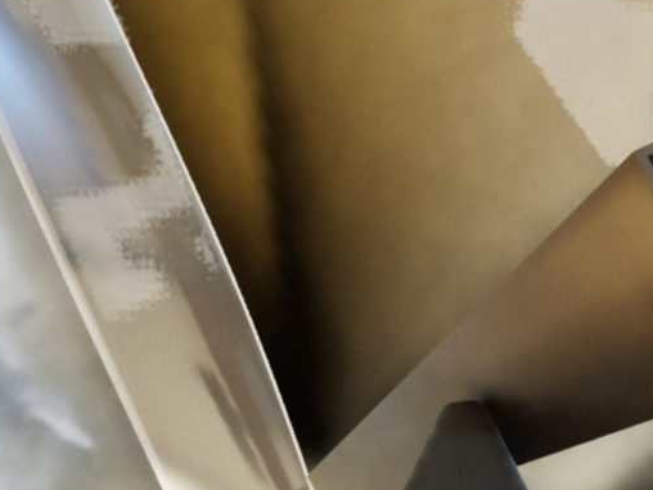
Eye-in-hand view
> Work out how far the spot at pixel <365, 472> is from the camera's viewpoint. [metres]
0.192 m
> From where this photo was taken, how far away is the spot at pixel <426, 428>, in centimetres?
13.6 cm
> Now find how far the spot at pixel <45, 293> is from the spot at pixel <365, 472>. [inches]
3.1 in
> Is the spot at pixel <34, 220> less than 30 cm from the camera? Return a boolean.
True
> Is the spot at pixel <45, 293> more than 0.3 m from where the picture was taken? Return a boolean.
False
